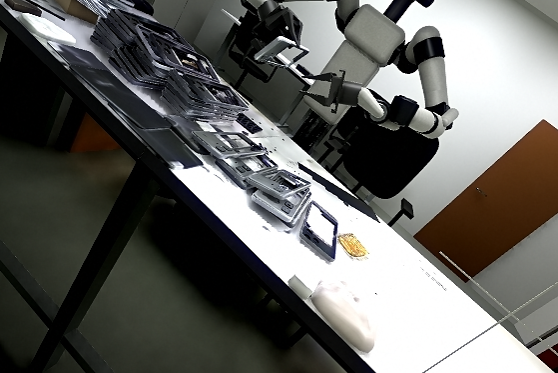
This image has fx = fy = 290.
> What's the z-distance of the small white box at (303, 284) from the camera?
That's 40.5 cm.
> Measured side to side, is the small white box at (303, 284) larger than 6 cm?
No.
